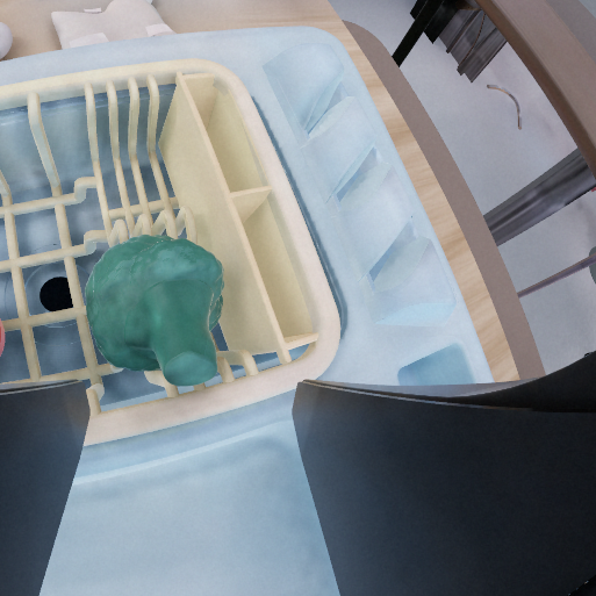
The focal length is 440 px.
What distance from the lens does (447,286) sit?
153mm

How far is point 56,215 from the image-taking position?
17.4 centimetres

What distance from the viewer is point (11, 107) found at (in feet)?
0.42

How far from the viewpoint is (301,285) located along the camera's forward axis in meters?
0.15

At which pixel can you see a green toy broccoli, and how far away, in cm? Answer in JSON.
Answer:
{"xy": [141, 324], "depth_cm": 12.7}

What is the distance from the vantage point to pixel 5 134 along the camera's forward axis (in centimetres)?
13.7

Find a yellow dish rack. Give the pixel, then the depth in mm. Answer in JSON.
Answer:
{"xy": [227, 214], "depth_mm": 148}

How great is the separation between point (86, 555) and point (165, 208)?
0.16 metres

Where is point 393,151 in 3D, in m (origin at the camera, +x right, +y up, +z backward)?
(0.044, 0.062, -0.187)

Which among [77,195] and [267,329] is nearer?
[267,329]

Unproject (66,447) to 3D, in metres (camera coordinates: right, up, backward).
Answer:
(-0.044, -0.033, -0.079)

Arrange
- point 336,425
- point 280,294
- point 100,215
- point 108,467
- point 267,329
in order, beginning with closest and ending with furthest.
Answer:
point 336,425, point 108,467, point 267,329, point 280,294, point 100,215

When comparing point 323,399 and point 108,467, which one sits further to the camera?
point 108,467

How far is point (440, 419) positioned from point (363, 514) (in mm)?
29

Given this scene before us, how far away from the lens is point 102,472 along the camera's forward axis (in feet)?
0.41

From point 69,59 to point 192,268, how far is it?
0.354ft

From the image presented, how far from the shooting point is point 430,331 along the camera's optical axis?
0.559ft

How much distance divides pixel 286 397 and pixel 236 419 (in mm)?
18

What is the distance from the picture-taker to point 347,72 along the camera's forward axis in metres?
0.19
